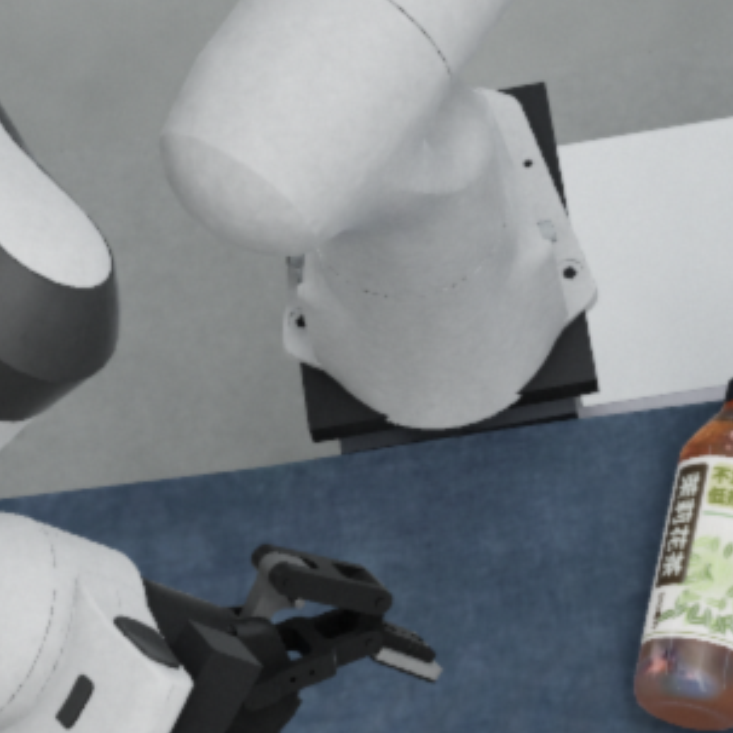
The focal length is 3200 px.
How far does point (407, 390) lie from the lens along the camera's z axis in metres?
1.834

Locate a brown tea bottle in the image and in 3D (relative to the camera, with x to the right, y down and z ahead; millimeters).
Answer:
(724,564), at (195, 108, 1739)

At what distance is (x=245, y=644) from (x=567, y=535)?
0.527 metres

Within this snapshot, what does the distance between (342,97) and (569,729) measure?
436 millimetres

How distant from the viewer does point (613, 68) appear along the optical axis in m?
2.811

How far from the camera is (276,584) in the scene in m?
1.324

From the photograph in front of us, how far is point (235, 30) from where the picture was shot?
1.547 meters

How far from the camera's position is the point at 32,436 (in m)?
2.742

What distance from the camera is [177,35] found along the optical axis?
2892mm

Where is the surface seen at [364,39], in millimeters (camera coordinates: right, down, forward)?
(-1, -156, 1532)

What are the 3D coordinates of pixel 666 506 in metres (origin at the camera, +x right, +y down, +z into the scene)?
(0.172, 0.080, 1.829)

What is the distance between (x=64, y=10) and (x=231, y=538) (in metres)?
1.159

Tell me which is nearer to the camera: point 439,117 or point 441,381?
point 439,117

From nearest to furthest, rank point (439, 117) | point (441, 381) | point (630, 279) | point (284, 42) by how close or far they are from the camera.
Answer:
point (284, 42) → point (439, 117) → point (441, 381) → point (630, 279)

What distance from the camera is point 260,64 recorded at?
152.6 centimetres

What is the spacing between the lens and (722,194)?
2.539m

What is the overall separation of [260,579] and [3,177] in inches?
8.24

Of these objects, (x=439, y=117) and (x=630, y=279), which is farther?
(x=630, y=279)
